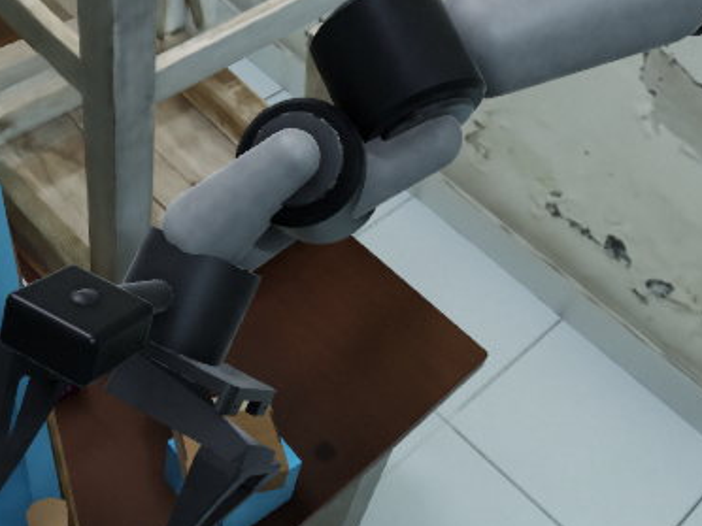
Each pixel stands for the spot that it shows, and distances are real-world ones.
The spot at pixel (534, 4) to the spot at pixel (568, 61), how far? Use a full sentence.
distance from the spot at pixel (534, 4) to the spot at pixel (568, 61) is roughly 0.032 m
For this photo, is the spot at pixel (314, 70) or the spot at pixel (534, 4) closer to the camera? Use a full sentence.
Of the spot at pixel (314, 70) and the spot at pixel (534, 4), nearest the camera position is the spot at pixel (534, 4).
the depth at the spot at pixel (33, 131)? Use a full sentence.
Measured from the camera, the spot at pixel (33, 131) is 1.199 m away.
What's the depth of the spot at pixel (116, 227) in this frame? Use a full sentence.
The estimated depth of the spot at pixel (116, 227) from the camera is 0.890 m.
